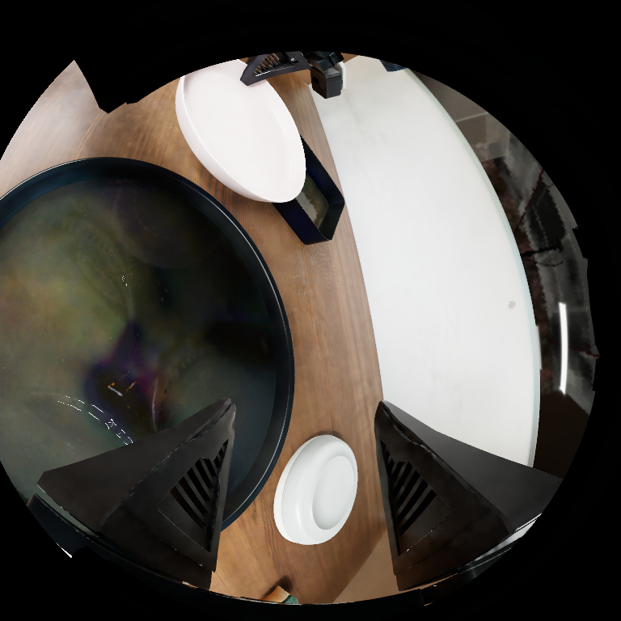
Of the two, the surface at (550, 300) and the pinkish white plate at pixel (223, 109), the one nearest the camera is the pinkish white plate at pixel (223, 109).
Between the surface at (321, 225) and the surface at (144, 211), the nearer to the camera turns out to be the surface at (144, 211).
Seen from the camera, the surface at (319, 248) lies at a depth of 43.1 cm.
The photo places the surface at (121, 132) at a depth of 15.1 cm.
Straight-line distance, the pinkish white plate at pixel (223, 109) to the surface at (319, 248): 30.0 cm.
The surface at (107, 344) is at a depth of 13.4 cm.
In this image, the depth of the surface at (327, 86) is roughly 20.4 cm.
